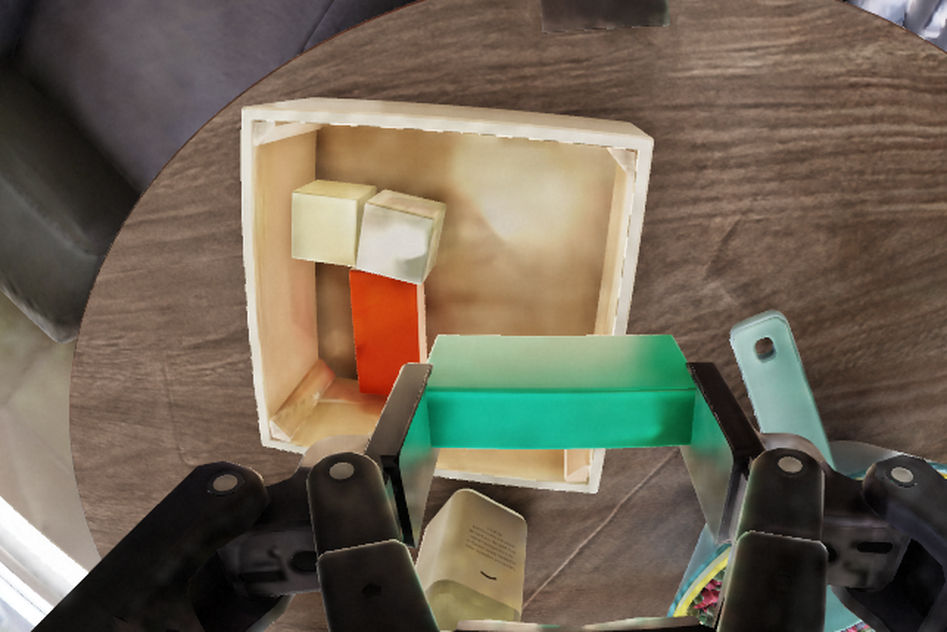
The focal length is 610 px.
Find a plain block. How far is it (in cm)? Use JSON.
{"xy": [317, 232], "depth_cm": 22.2}
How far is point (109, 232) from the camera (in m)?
0.796
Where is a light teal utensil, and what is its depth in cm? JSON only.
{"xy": [790, 391], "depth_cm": 19.7}
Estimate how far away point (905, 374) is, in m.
0.264
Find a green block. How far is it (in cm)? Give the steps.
Location: (527, 413)
Edge pixels: (426, 391), (694, 391)
Span in pixels = 694 - 426 = 268 px
Real span ≈ 5.4 cm
Distance from the camera = focal length · real span / span in pixels = 610 · 5.4 / 268 = 12.3 cm
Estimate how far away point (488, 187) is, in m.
0.241
